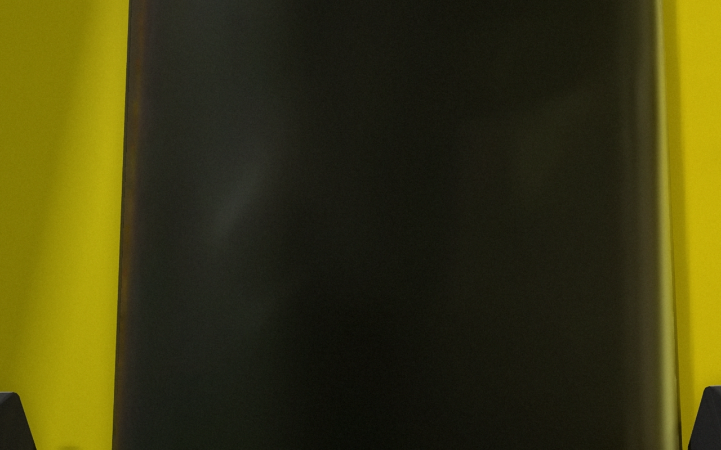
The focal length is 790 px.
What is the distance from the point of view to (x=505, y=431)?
10.9cm

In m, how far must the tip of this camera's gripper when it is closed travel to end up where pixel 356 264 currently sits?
0.022

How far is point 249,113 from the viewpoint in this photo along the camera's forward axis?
11.6cm

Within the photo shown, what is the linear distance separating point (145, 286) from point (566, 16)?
74 millimetres

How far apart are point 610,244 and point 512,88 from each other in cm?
2.7

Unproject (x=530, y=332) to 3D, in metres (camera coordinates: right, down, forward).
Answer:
(0.024, 0.015, 0.111)

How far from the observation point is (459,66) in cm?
11.6

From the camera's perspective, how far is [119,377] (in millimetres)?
111

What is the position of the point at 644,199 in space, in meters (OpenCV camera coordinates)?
(0.041, -0.004, 0.113)

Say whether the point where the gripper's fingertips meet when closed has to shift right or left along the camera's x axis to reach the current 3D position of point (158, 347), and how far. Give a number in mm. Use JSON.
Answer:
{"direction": "left", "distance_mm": 29}

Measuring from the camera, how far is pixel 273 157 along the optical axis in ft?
0.377

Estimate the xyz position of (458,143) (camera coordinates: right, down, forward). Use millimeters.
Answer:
(14, -12, 115)

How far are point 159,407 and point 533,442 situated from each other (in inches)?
2.07

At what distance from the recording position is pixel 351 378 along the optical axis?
0.363ft

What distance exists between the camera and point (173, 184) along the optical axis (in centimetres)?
11.5

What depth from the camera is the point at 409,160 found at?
0.115 meters

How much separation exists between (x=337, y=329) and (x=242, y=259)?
1.7cm

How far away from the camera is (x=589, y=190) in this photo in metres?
0.114

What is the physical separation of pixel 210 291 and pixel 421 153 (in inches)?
1.43

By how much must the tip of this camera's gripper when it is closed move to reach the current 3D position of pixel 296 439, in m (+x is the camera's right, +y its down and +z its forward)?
(-0.009, 0.002, -0.003)
